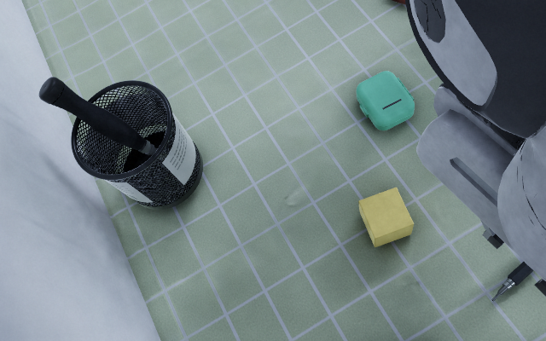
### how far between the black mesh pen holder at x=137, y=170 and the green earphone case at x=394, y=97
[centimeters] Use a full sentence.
The estimated distance from the green earphone case at x=394, y=97 to the black mesh pen holder at x=137, y=170 is 24.0 centimeters.

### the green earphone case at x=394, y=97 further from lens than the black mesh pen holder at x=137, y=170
yes

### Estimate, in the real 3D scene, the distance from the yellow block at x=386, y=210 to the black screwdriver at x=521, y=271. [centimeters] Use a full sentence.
The distance separating the yellow block at x=386, y=210 and the black screwdriver at x=521, y=271 is roughly 11.5 centimeters.

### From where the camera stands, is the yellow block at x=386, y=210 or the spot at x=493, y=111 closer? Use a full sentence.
The yellow block at x=386, y=210 and the spot at x=493, y=111 differ in depth, and the closer of them is the spot at x=493, y=111.

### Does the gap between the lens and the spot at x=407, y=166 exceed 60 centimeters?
no

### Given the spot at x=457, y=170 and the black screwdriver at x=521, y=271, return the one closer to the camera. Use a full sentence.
Of the spot at x=457, y=170 and the black screwdriver at x=521, y=271, the shallower in depth is the spot at x=457, y=170.

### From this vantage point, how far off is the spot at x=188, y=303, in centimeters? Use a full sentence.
The camera depth at the spot at x=188, y=303 is 43.2 centimeters.

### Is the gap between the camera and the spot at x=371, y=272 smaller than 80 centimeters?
yes

